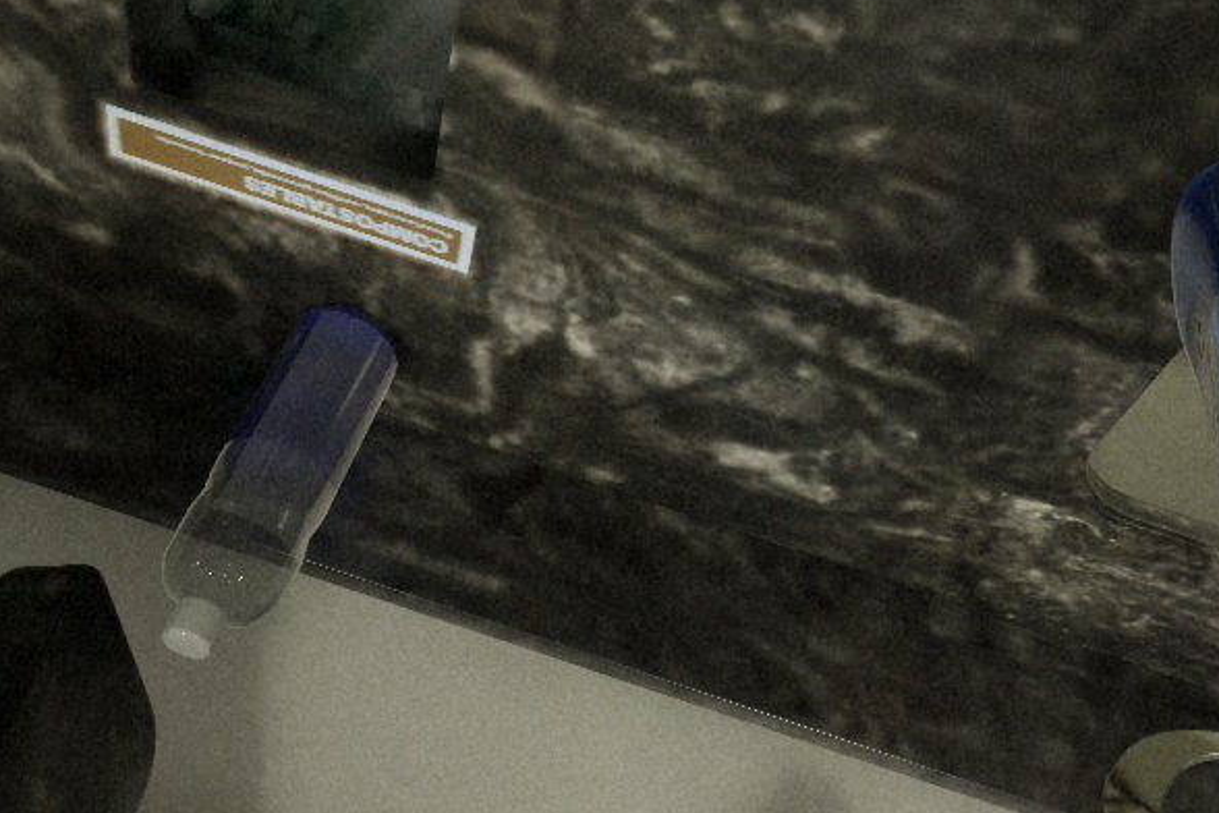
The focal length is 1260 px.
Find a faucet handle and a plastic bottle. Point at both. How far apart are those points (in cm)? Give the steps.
Faucet handle: at (1143, 776), depth ≈ 63.5 cm
Plastic bottle: at (309, 432), depth ≈ 59.6 cm
Difference in the image plane ≈ 44.6 cm
Depth difference = 63.5 - 59.6 = 3.9 cm
Distance = √(difference in the image plane² + depth difference²) = √(44.6² + 3.9²) = 44.8 cm
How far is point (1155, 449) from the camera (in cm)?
66.2
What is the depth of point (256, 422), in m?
0.597
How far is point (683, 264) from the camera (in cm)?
57.4
